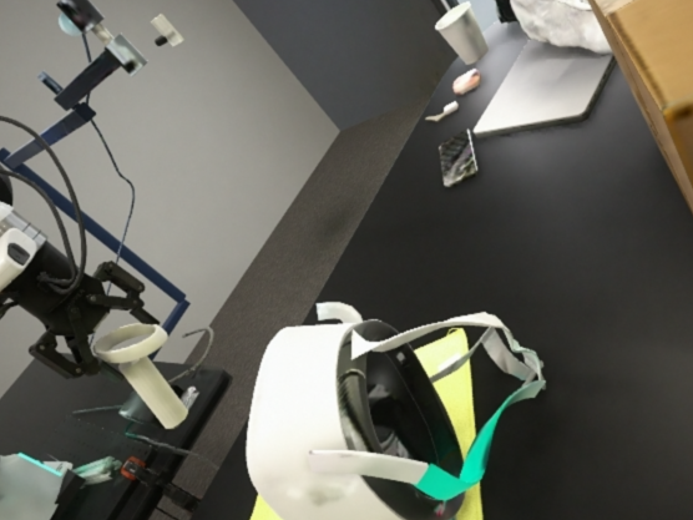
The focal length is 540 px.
* **the controller at [150, 387] observed depth:** 71.5 cm
* **the white cup at [455, 21] observed depth:** 112.7 cm
* **distance between the white cup at [455, 21] and the phone at [453, 158]:** 37.3 cm
* **distant one of the laptop at [555, 96], the surface at [130, 356]:** the laptop at [555, 96]
* **far object the surface at [400, 459] vs the phone at [453, 158]:** the phone at [453, 158]
* **the vr headset at [377, 419] depth value:** 54.5 cm
